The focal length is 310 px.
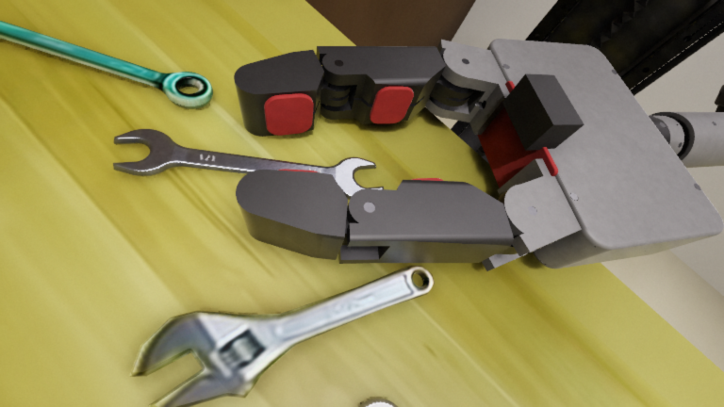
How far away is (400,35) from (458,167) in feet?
3.319

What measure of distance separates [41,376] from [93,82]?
0.164 meters

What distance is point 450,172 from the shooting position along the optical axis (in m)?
0.249

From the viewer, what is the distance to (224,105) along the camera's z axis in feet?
0.699

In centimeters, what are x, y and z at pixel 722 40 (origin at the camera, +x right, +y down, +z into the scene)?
(121.2, -54.6, 103.4)

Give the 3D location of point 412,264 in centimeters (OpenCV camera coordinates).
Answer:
(3.3, 4.0, 20.1)

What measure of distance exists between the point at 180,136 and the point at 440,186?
162mm

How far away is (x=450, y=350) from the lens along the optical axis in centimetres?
18.2

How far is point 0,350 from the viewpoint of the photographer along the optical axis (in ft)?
0.412

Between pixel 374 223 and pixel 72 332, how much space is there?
0.466 ft

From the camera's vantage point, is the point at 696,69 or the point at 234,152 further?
the point at 696,69

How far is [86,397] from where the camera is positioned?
0.127 m

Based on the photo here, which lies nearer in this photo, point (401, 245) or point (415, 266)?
point (401, 245)

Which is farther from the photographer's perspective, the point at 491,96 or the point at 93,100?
the point at 491,96

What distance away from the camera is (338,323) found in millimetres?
162

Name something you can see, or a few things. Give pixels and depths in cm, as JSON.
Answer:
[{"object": "silver adjustable wrench", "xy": [227, 338], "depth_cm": 14.3}, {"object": "green ratcheting wrench", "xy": [184, 100], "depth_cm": 19.5}, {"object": "dark grey open-end wrench", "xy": [342, 171], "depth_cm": 21.1}]

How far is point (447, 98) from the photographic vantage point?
23.5 centimetres

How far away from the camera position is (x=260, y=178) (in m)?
0.152
